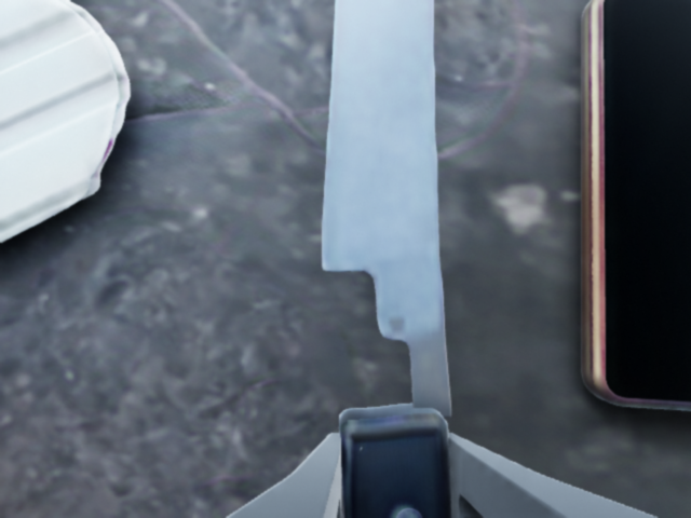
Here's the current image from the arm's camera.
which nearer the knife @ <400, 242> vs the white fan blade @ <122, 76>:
the knife
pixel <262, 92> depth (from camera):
0.151m
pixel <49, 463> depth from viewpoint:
0.138m
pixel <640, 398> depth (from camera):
0.128m
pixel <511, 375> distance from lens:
0.139m
